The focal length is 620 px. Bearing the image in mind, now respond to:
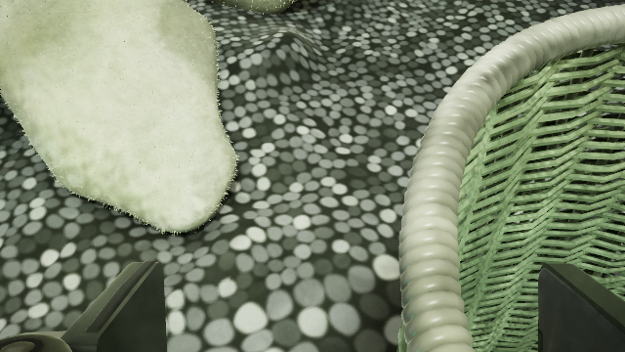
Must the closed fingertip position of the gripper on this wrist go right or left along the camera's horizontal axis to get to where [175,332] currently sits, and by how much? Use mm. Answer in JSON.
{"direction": "left", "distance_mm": 99}

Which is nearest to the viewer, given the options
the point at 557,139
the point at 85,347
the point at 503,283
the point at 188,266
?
the point at 85,347

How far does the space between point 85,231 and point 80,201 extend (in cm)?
3.1

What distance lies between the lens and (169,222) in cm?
45.3

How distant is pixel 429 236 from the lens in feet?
0.427

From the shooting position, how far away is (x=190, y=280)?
427 millimetres

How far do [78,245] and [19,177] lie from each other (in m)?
0.092

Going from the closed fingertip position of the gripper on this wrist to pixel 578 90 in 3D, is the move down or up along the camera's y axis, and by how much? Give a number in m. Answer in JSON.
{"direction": "up", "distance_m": 0.055}

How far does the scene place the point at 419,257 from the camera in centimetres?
12.8

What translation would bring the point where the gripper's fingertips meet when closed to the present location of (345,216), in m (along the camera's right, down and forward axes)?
(0.017, 0.006, 0.345)

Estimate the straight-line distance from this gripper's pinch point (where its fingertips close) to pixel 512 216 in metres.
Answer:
0.141

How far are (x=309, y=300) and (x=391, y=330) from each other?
2.31 inches

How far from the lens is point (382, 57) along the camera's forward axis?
646 mm

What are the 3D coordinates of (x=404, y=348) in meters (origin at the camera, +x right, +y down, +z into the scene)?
(0.022, 0.040, 0.144)

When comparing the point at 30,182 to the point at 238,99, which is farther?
the point at 238,99

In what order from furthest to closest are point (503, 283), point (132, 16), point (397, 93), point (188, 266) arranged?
1. point (397, 93)
2. point (132, 16)
3. point (188, 266)
4. point (503, 283)

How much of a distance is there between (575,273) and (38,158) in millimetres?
490

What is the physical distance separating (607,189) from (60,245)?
14.63 inches

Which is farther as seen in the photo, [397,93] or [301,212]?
[397,93]

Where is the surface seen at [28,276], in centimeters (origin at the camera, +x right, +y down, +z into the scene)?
(-20.4, 7.2, 44.4)

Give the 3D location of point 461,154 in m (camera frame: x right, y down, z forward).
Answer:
(0.037, -0.005, 0.151)

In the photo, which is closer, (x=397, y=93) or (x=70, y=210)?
(x=70, y=210)

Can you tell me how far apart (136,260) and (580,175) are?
0.313m

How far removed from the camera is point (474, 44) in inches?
26.06

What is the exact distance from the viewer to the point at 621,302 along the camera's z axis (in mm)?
96

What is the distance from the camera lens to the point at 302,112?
569 mm

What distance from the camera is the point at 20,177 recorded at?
1.636 ft
